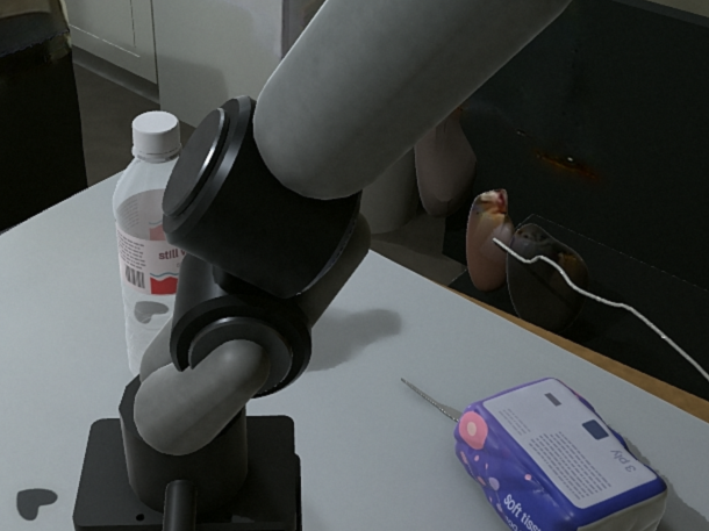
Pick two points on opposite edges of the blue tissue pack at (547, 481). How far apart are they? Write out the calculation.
Physical size ≈ 9.5 cm
Endpoints: (505, 522), (607, 425)
Apparent size = √((607 - 505)² + (522 - 425)²) = 141 px
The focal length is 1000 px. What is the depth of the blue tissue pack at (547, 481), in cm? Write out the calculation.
Depth = focal length · physical size / apparent size = 1000 · 9.5 / 141 = 67.4 cm
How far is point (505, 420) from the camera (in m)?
0.67
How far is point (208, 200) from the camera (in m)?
0.36
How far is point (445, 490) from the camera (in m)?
0.69
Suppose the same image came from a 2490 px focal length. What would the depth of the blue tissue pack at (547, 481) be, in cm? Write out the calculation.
Depth = focal length · physical size / apparent size = 2490 · 9.5 / 141 = 167.8 cm
